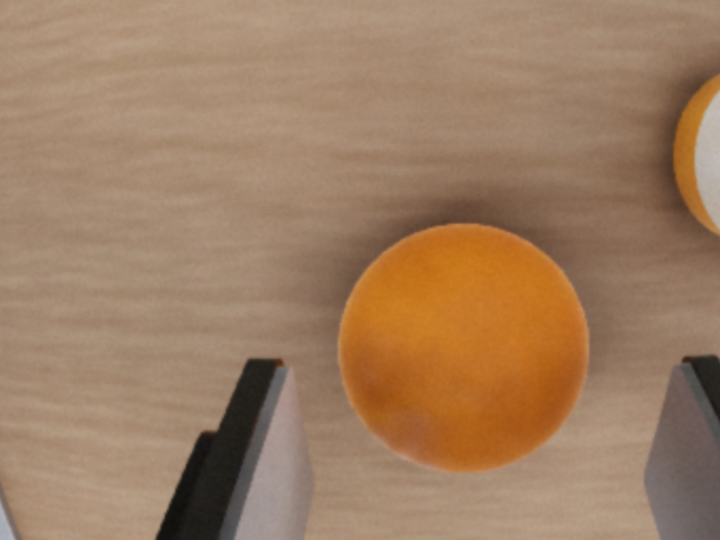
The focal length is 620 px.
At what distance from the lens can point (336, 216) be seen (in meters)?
0.142

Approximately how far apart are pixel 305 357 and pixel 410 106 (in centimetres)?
6.6

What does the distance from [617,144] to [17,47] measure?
0.511ft

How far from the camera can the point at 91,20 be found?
0.454 feet

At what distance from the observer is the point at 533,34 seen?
12.6 centimetres

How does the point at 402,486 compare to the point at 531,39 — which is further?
the point at 402,486

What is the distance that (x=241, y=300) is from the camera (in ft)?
0.494

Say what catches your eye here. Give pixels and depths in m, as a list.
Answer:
- toy orange (459, 393): 0.097 m

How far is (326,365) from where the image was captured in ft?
0.499

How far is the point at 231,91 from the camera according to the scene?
0.139 meters

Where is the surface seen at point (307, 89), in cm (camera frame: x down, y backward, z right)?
(-4.1, -13.6, -1.3)

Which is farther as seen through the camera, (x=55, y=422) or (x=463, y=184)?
(x=55, y=422)

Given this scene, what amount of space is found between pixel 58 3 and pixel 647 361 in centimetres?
17.7

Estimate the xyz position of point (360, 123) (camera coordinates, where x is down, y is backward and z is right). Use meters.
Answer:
(-0.033, -0.137, 0.000)

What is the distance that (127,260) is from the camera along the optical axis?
0.152 metres

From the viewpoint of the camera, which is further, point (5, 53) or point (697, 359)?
point (5, 53)

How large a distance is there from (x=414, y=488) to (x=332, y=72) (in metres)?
0.107

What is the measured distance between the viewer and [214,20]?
0.135 metres
